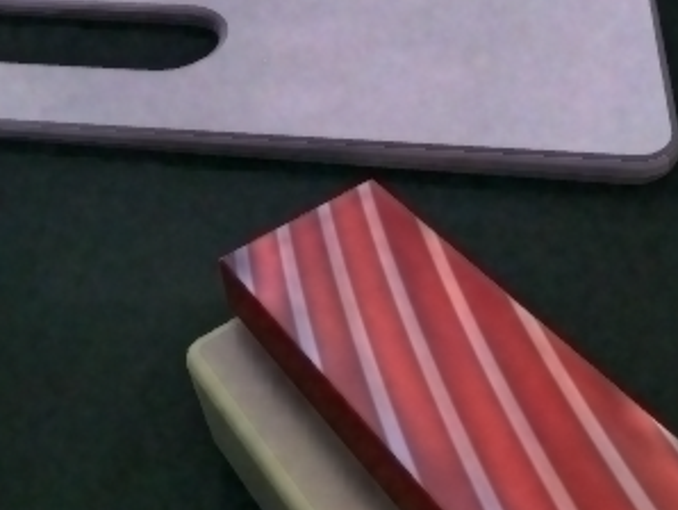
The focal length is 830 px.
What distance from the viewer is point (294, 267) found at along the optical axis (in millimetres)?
104

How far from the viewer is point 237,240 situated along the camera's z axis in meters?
0.153

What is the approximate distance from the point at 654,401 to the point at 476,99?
6.9 centimetres

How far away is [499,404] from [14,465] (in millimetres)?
76

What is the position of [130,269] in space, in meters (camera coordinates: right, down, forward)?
(-0.036, 0.002, 0.150)

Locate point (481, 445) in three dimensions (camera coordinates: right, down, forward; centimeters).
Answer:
(1.5, 1.9, 8.6)

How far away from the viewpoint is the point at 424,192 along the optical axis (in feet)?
0.516

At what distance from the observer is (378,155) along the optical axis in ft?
0.519

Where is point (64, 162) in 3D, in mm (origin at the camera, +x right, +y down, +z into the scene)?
(-55, -19, 170)

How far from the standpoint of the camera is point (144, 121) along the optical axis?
0.168m

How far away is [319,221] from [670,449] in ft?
0.164

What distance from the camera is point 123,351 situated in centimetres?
13.9

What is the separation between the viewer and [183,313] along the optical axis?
0.470 feet

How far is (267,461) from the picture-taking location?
0.100 metres

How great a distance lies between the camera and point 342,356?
9.5cm
